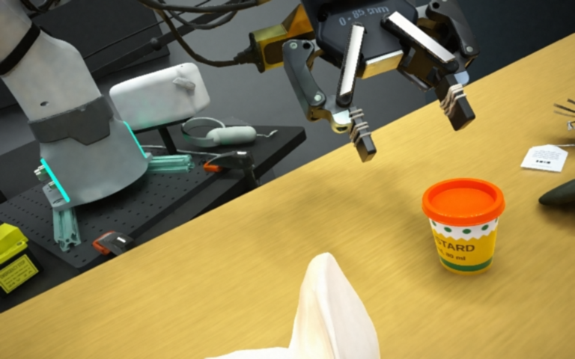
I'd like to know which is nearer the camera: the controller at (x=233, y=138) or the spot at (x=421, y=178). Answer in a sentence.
Depth-wise, of the controller at (x=233, y=138) and the spot at (x=421, y=178), the nearer is the spot at (x=421, y=178).
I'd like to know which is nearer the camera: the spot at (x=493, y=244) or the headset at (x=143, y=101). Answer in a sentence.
Depth-wise, of the spot at (x=493, y=244) and the headset at (x=143, y=101), the nearer is the spot at (x=493, y=244).
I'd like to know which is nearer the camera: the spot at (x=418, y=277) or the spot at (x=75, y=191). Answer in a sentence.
Depth-wise, of the spot at (x=418, y=277) and the spot at (x=75, y=191), the nearer is the spot at (x=418, y=277).
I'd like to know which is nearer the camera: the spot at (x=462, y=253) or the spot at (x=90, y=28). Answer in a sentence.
Depth-wise, of the spot at (x=462, y=253) and the spot at (x=90, y=28), the nearer is the spot at (x=462, y=253).
